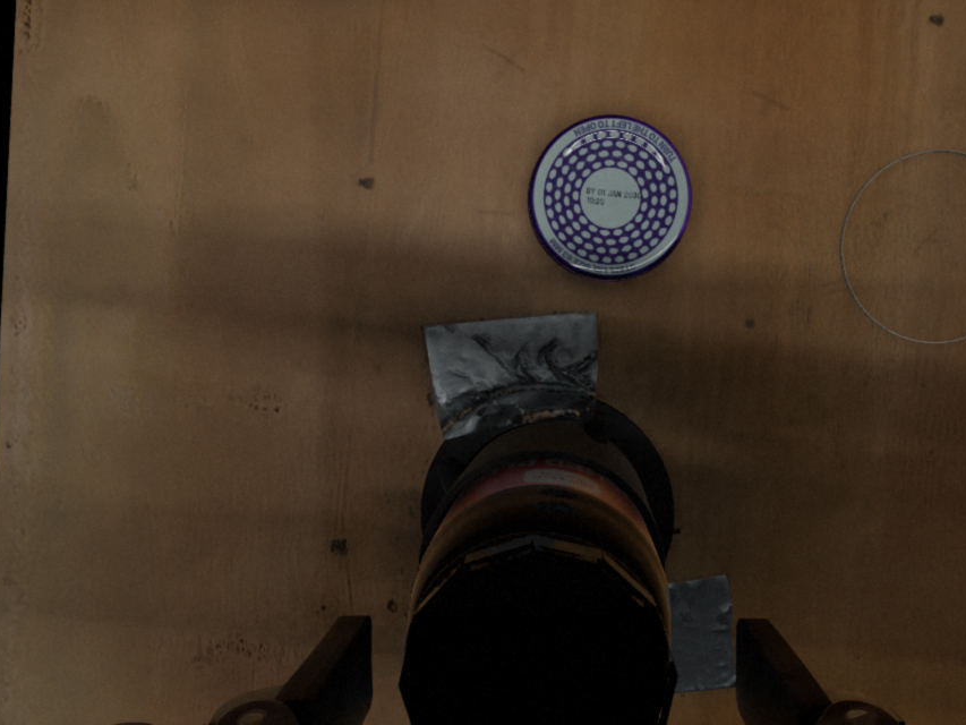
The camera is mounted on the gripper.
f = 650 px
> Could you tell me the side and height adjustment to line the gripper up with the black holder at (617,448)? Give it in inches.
right 1.0 inches; up 1.1 inches
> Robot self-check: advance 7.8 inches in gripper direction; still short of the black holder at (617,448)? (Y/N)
N
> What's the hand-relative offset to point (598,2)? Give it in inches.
right 0.7 inches; up 8.2 inches; forward 4.5 inches
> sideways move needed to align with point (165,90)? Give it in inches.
left 6.3 inches
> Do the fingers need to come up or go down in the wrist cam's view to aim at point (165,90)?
up
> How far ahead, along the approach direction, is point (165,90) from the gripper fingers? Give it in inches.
4.5 inches
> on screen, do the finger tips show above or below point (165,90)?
below
